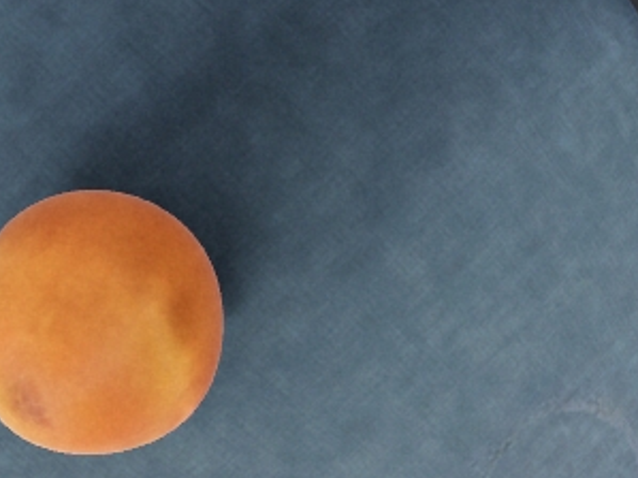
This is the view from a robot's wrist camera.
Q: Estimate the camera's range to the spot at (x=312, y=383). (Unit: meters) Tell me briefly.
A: Seen from the camera, the spot at (x=312, y=383) lies at a depth of 0.194 m.
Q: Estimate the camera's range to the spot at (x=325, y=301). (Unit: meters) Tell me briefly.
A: Seen from the camera, the spot at (x=325, y=301) lies at a depth of 0.191 m.
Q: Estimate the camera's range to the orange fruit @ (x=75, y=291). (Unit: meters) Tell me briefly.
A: Seen from the camera, the orange fruit @ (x=75, y=291) lies at a depth of 0.106 m.
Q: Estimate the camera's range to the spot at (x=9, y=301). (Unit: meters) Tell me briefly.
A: Seen from the camera, the spot at (x=9, y=301) lies at a depth of 0.104 m.
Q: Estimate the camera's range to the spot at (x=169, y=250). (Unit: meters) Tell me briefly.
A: Seen from the camera, the spot at (x=169, y=250) lies at a depth of 0.124 m.
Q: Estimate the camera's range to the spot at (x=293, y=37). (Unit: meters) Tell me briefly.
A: Seen from the camera, the spot at (x=293, y=37) lies at a depth of 0.177 m.
